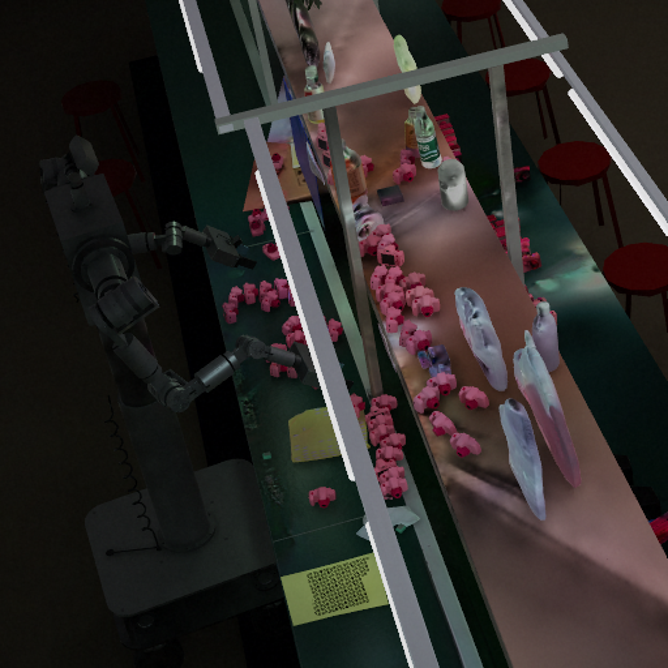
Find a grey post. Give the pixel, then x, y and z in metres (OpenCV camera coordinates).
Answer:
[351,226], at (0.051, -0.310, 4.345)

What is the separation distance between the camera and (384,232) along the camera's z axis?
15.055 ft

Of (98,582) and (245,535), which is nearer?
(245,535)

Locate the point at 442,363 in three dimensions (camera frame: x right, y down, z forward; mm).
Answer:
(294, 79, 4073)

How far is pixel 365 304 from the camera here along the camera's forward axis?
451.9 centimetres

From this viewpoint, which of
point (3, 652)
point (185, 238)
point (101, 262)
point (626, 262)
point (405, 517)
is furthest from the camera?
point (626, 262)

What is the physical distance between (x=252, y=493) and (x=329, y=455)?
1.731ft

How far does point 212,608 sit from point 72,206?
57.63 inches

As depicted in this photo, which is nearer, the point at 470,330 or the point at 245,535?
the point at 470,330

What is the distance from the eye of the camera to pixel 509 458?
3.72 meters

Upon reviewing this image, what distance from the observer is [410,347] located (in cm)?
414.9

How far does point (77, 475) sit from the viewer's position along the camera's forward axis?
231.16 inches

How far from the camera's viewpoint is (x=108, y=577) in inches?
189.29

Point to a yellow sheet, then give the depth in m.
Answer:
[345,586], 4.154 m

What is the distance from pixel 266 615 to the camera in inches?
195.49

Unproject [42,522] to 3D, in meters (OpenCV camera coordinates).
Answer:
(-1.101, 0.712, 5.694)

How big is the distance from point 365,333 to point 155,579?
3.403 feet

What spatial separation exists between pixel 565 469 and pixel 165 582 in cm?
160.8

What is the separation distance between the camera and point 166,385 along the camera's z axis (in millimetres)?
4057
